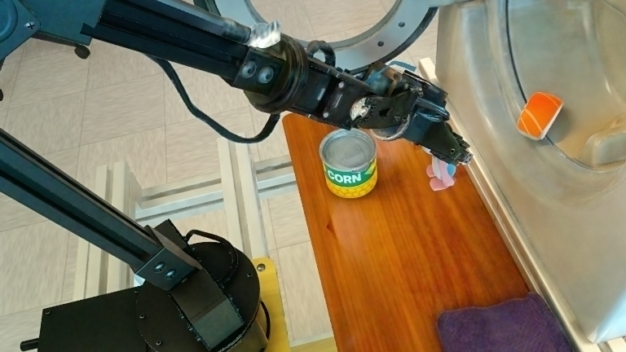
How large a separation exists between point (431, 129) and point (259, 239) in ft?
0.730

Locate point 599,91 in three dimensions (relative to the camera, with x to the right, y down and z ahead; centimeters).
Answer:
(29.5, -8.7, 54.0)

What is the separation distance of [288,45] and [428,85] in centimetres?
15.3

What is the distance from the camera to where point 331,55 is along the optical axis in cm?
36.0

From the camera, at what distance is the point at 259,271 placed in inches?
20.33

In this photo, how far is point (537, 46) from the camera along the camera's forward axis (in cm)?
55.0

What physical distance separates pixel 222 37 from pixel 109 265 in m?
0.381

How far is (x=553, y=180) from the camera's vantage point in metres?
0.486

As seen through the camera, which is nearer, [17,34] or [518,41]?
[17,34]

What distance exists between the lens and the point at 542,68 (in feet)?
1.806

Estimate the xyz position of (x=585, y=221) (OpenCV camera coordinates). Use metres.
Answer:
(0.211, 0.035, 0.407)

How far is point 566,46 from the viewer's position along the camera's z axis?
55.0 cm

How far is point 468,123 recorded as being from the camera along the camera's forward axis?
1.994ft

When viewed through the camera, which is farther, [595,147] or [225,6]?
[225,6]

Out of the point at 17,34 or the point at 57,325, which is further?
the point at 57,325

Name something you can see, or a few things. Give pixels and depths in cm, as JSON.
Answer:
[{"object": "orange salmon sushi toy", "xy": [545, 107], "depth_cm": 50.2}]

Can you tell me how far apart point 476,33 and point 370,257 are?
267mm

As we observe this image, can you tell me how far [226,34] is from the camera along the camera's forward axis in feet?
0.885
